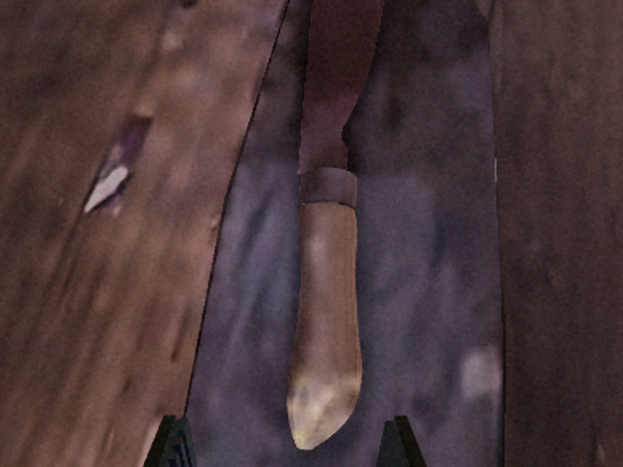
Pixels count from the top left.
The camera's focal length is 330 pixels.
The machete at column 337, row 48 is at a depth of 0.239 meters.
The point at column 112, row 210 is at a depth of 0.325 meters.
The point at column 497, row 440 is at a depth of 0.193 meters.
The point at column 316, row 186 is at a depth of 0.198 meters.
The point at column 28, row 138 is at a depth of 0.342 meters.
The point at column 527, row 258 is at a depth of 0.324 meters.
